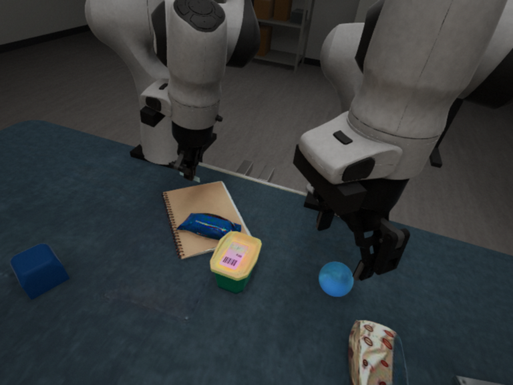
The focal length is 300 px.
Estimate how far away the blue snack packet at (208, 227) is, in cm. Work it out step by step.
Actual size ~ 5.4 cm
Edges: (206, 237), (212, 213)
Size in the image = sqrt((212 - 206)**2 + (237 - 213)**2) = 25 px
Distance = focal length * actual size / size in the image = 300 * 5.4 / 25 = 64.8 cm
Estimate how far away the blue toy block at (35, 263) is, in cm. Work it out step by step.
Actual size ~ 7.9 cm
Edges: (27, 249), (49, 289)
Size in the image = sqrt((49 - 27)**2 + (289 - 249)**2) = 46 px
Distance = focal length * actual size / size in the image = 300 * 7.9 / 46 = 51.5 cm
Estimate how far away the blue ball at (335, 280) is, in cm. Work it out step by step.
Actual size ~ 6.1 cm
Edges: (335, 261), (335, 296)
Size in the image = 296 - 261 = 35 px
Distance = focal length * actual size / size in the image = 300 * 6.1 / 35 = 52.3 cm
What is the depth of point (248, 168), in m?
0.907
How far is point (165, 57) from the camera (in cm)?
46.3
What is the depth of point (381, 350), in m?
0.431
